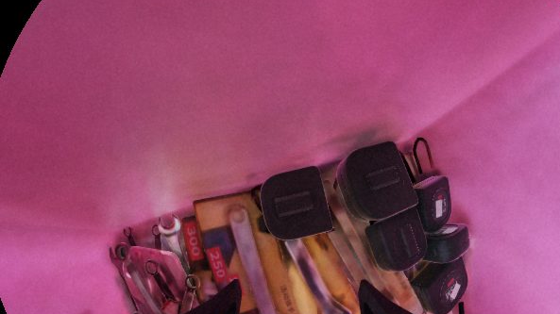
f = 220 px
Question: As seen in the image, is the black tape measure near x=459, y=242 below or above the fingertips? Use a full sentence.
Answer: The black tape measure near x=459, y=242 appears above the fingertips in the image.

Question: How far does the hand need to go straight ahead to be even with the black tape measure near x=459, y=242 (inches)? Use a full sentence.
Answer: In the pointing direction, the distance still to close between the jaws and the black tape measure near x=459, y=242 is 3.1 in.

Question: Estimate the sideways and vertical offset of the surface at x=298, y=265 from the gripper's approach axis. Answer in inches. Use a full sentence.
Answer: To center the surface at x=298, y=265 on the tool axis, the gripper moves 0.1 in left and 2.5 in down.

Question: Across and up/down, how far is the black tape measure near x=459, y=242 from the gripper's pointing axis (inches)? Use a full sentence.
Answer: Aligning the claw with the black tape measure near x=459, y=242 in the gripper frame takes 7.6 in right and 1.3 in down.

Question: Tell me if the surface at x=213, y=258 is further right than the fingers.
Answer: no

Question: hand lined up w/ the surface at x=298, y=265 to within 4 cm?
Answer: no

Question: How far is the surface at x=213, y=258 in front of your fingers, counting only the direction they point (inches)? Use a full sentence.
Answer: Only counting the approach direction, the surface at x=213, y=258 is forward of the fingertip plane by 2.8 in.

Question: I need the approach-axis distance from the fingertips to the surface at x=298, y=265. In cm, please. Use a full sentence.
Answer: The fingertips would come level with the surface at x=298, y=265 after a forward move of 9.6 cm.

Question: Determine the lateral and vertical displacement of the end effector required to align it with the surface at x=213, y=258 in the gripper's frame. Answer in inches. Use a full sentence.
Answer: The alignment correction needed for the surface at x=213, y=258 in the gripper's frame is 3.6 in left and 1.5 in down.

